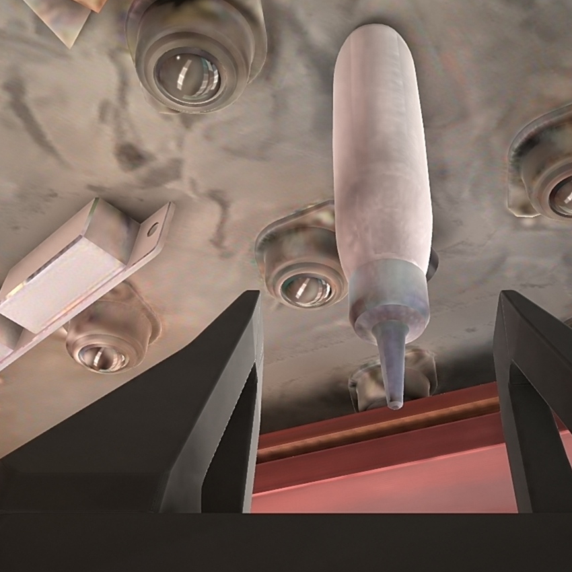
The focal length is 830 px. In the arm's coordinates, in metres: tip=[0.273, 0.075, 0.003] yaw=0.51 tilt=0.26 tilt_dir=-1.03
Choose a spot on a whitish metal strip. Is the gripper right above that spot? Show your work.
Whitish metal strip: pixel (63, 282)
Where the gripper would land: (377, 297)
Error right in the image: about -0.083 m
Error up in the image: about -0.050 m
Image right, in the arm's axes = (cos(yaw), sin(yaw)) = (cos(0.51), sin(0.51)) = (0.873, 0.488)
Image up, in the arm's axes = (-sin(yaw), cos(yaw)) = (-0.488, 0.873)
Move = error right * image right + error up * image up = -0.083 * (0.873, 0.488) + (-0.050) * (-0.488, 0.873) = (-0.048, -0.084) m
Goal = tip + move = (0.273, 0.075) + (-0.048, -0.084) = (0.225, -0.009) m
Length of the move = sqrt((-0.048)^2 + (-0.084)^2) = 0.097 m
Lined up (within 0.02 m)? 0.097 >= 0.02, so no
